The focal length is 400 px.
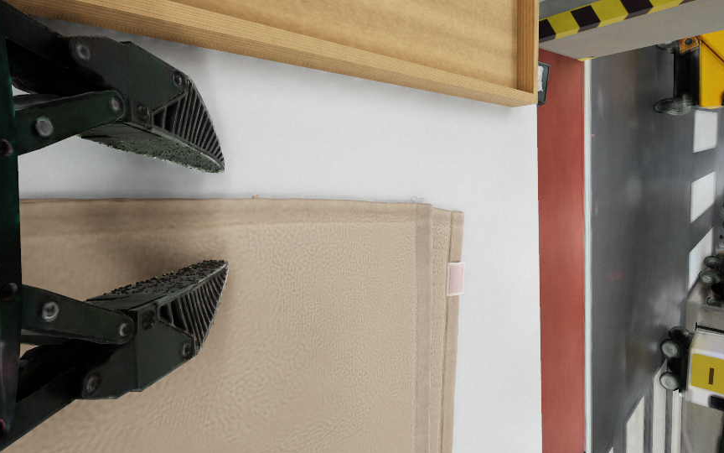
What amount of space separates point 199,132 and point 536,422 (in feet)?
1.582

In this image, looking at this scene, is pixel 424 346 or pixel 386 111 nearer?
pixel 386 111

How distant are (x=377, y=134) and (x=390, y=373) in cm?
17.0

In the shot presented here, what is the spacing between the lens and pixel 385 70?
0.782ft

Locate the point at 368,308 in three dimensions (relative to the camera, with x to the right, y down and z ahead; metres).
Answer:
(0.005, 0.055, 0.269)

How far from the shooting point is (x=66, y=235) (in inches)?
6.45

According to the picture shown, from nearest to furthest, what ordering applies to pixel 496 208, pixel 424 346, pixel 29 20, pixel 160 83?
pixel 29 20 < pixel 160 83 < pixel 424 346 < pixel 496 208

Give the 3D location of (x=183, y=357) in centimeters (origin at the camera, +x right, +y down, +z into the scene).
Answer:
(-6.2, 4.6, 14.5)

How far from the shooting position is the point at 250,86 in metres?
0.210

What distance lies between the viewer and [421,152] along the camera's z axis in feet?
0.979

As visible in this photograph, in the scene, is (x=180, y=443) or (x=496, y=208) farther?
(x=496, y=208)

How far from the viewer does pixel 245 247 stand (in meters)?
0.211

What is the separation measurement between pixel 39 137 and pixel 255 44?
0.394 feet

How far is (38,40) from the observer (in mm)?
95

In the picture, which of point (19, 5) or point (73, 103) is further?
point (19, 5)

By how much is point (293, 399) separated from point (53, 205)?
0.509ft

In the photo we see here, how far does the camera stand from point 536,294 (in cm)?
43.8

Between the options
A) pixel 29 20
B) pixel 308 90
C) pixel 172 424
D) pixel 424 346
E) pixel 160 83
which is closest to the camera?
pixel 29 20

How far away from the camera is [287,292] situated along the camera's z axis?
22.8 centimetres

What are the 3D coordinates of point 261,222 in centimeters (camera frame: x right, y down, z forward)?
(-5.3, -0.2, 21.5)

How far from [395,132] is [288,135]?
0.279ft

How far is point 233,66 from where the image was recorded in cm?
20.4

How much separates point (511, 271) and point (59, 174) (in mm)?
365
